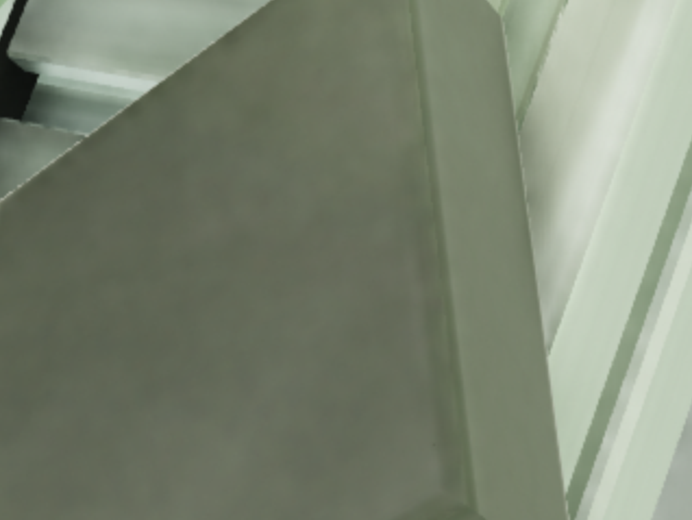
The distance between the lens and the spot at (423,405) is thirty-six centimetres.
From the lens, the dark flat box at pixel (279,310) is about thirty-eight centimetres away.
The picture puts the spot at (342,320) at a depth of thirty-seven centimetres.
The distance from the spot at (46,94) to the dark flat box at pixel (279,310) is eleven centimetres.
The Euclidean distance from the spot at (377,264) to the spot at (423,405) measures two centimetres.
